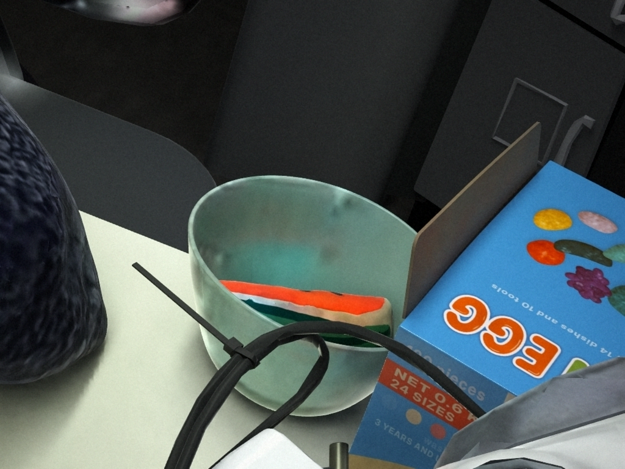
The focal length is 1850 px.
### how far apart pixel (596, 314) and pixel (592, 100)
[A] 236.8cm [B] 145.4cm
[B]

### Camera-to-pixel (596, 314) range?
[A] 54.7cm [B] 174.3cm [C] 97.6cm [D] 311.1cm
[C]

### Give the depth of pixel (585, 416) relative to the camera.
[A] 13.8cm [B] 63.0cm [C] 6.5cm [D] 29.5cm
[B]

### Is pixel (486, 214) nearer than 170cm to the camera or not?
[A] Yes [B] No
[A]

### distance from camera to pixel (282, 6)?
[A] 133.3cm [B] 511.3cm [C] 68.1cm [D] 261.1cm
[D]

